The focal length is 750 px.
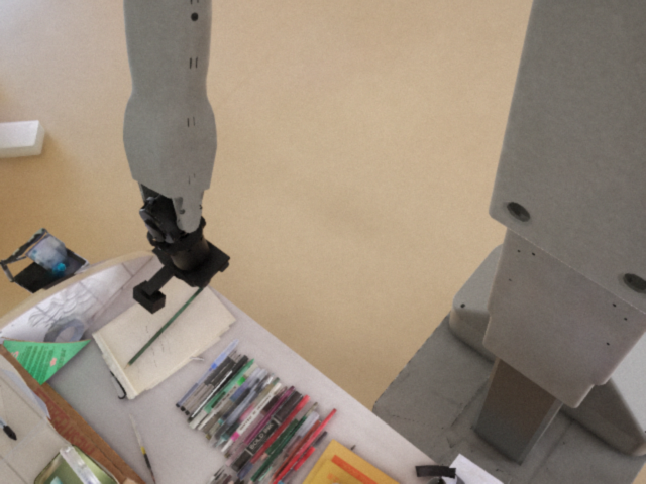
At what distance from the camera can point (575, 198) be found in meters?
0.620

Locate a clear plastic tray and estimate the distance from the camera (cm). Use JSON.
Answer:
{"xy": [21, 402], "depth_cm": 99.1}

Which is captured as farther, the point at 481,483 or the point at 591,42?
the point at 481,483

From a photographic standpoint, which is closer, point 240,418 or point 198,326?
point 240,418

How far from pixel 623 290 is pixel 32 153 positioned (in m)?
2.035

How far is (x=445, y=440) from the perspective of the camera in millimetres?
1568

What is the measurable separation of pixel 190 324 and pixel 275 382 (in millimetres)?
172

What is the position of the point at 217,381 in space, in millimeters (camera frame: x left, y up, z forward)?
(161, -214, 1151)

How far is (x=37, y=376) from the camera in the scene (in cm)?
115.2

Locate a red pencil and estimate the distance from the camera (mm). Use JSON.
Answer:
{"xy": [302, 451], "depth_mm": 1090}

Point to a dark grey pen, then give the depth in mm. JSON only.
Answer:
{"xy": [183, 407], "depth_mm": 1134}

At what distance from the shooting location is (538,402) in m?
1.217

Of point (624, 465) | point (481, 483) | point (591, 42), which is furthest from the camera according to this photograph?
point (624, 465)

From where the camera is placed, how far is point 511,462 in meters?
1.538

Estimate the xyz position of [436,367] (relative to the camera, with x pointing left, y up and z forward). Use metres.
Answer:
(-0.248, -0.275, 1.645)

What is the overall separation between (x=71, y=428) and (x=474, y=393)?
898 mm

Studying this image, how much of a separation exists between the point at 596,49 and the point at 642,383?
43.64 inches

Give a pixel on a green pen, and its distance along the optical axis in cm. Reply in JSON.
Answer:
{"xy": [206, 410], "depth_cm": 112.7}

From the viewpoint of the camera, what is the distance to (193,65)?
90.8 cm

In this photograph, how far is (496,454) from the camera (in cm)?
154.8

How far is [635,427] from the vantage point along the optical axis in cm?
142.4
